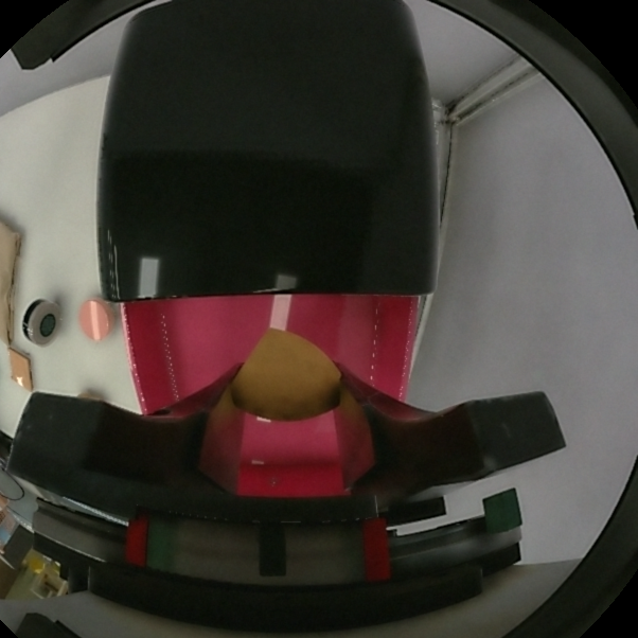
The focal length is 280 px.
1. For alignment with the round jar at <47, 326>, is a rightward move of the end effector required? (Y/N)
N
2. Along the line the hand is pointing, how far ahead of the fingertips does the round jar at <47, 326> lie? Use centimeters. Answer in a sentence.
The round jar at <47, 326> lies ahead of the gripper tips, along the gripper axis, by 11.6 cm.
